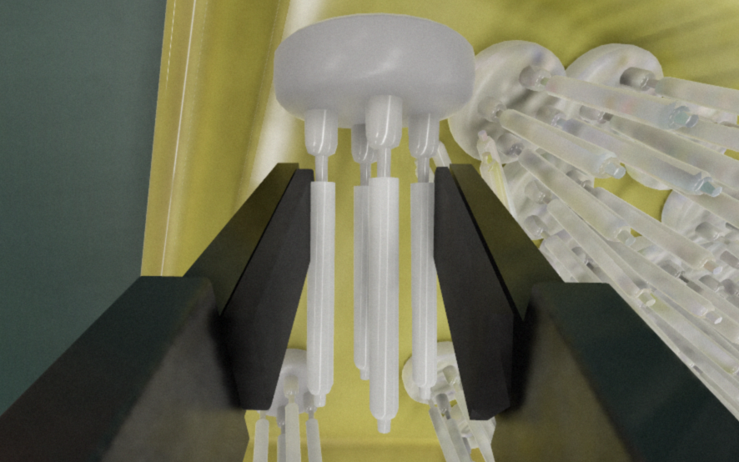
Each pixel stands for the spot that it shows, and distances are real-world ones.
d(the spot at (366,293), the spot at (623,100)):
6.3 cm
the spot at (456,37) distance to camera:
6.0 cm
the spot at (213,4) camera depth:
7.5 cm
line length the spot at (97,313) to the spot at (663,285):
20.0 cm
depth of the spot at (663,285):
10.7 cm
